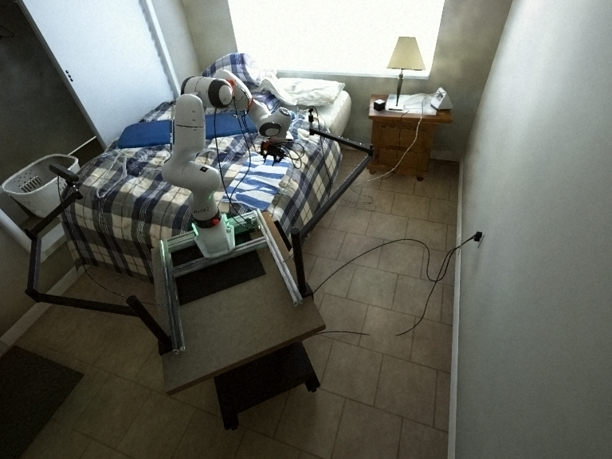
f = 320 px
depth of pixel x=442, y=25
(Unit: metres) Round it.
Approximately 2.4 m.
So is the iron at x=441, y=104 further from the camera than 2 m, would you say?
Yes.
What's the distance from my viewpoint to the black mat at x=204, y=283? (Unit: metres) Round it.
It's 1.4 m away.
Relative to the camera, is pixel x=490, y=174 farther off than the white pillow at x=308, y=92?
No.
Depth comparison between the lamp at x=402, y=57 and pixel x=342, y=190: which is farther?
The farther one is the lamp at x=402, y=57.
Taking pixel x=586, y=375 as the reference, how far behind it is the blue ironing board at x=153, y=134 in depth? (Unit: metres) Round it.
1.7 m more distance.
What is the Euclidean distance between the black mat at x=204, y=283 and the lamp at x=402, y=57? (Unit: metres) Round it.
It's about 2.0 m.
